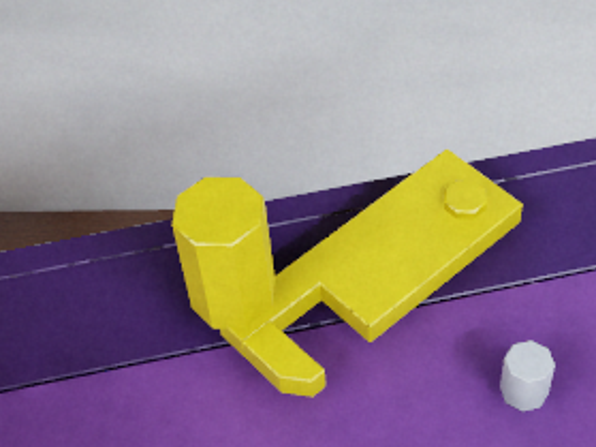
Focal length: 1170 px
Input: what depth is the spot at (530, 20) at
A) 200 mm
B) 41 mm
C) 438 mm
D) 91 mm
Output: C
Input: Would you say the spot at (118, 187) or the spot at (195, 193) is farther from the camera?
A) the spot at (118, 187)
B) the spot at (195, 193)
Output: A
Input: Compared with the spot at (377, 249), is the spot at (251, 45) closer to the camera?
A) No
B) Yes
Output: A
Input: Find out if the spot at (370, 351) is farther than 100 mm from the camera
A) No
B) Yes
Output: B
